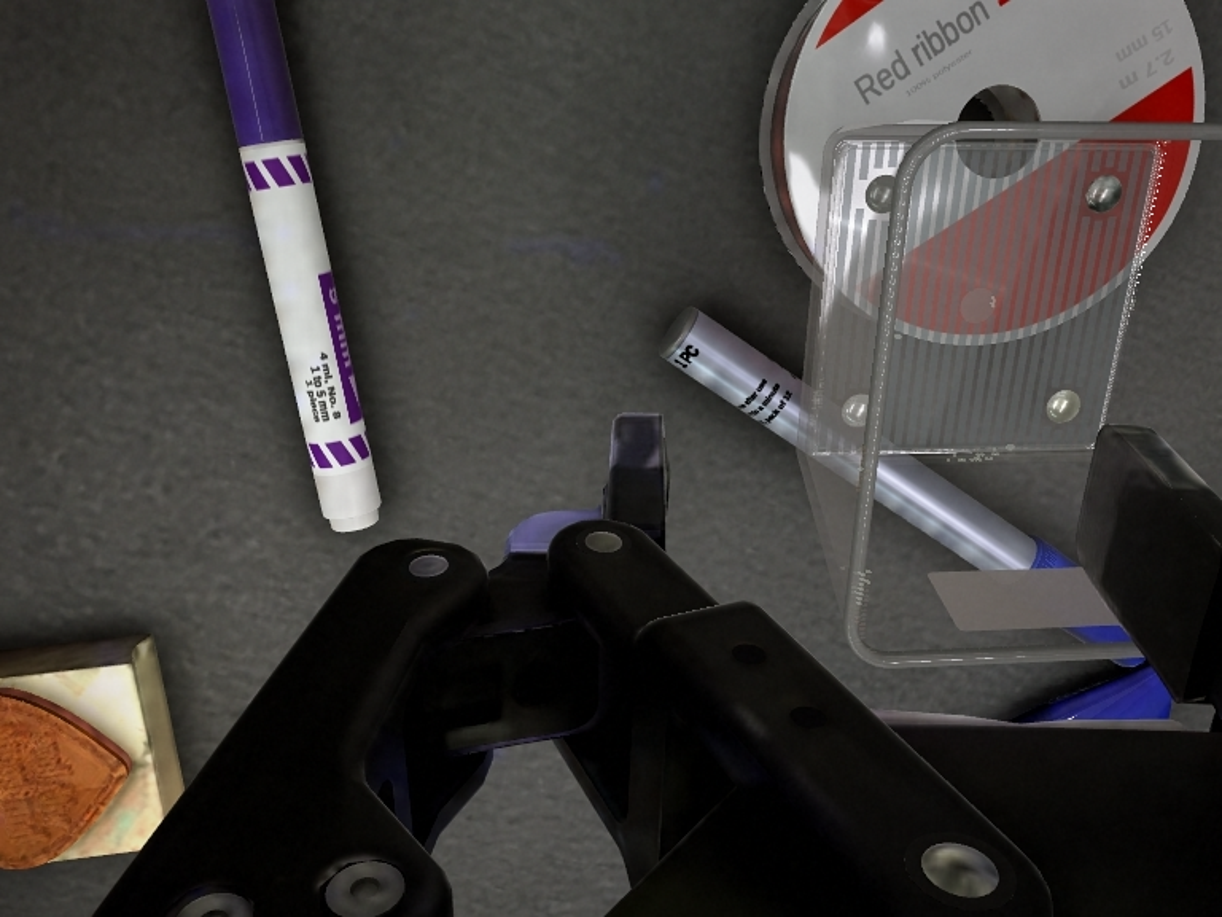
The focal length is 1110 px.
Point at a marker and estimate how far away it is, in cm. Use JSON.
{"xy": [761, 401], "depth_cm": 27.4}
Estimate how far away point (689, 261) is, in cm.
27.9
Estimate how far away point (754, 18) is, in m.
0.265
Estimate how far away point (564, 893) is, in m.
0.322
